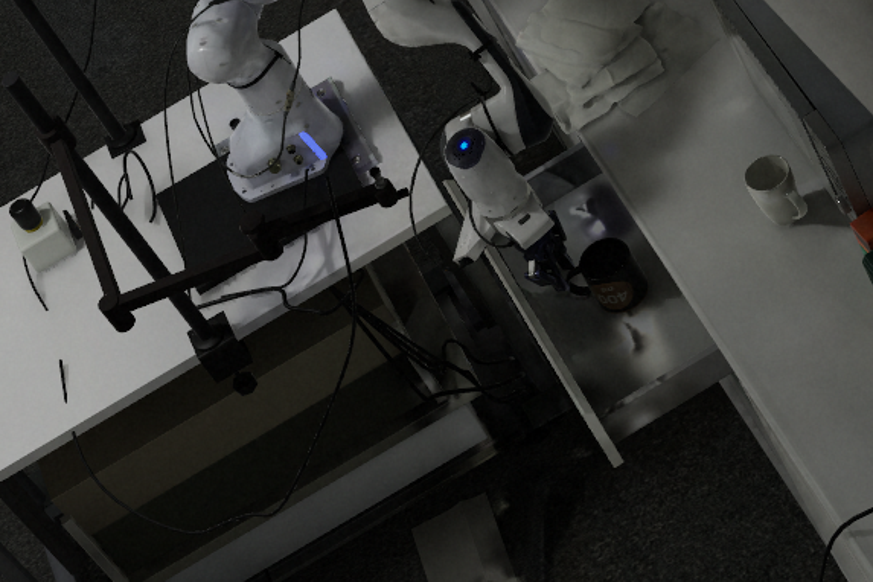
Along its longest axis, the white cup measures 0.4ft.
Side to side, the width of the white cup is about 0.2ft.
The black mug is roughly 0.4ft across.
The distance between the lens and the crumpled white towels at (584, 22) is 15.1ft.
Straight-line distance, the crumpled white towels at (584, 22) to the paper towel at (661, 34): 0.5ft.
